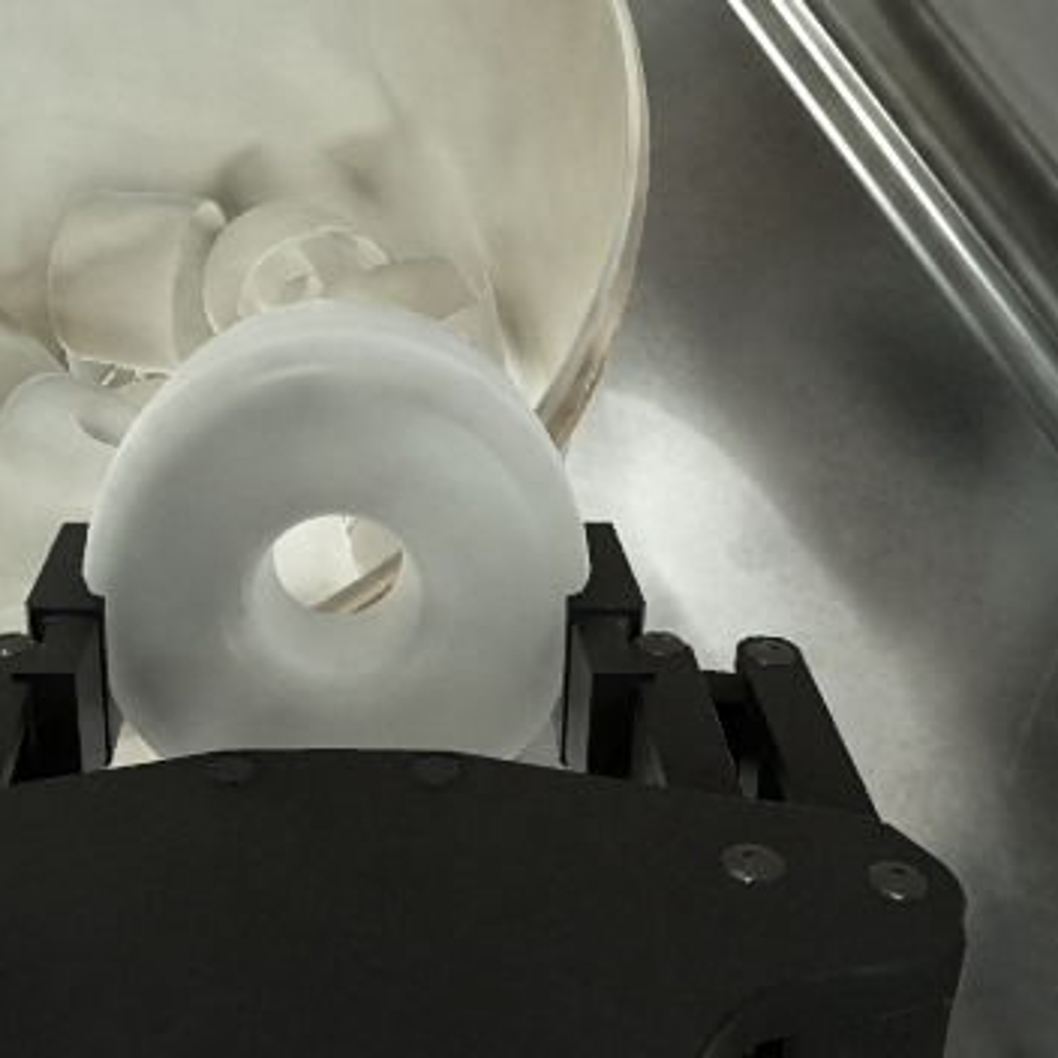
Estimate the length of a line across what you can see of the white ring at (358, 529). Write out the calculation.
Physical size ≈ 4.9 cm
Edges: (87, 529), (585, 529)
Size in the image = 585 - 87 = 498 px
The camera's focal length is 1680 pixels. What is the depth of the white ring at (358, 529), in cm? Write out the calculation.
Depth = focal length * physical size / size in the image = 1680 * 4.9 / 498 = 16.5 cm
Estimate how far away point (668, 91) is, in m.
0.602
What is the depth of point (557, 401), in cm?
27.2
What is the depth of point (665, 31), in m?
0.611
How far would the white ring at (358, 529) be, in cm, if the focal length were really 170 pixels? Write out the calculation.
Depth = focal length * physical size / size in the image = 170 * 4.9 / 498 = 1.7 cm
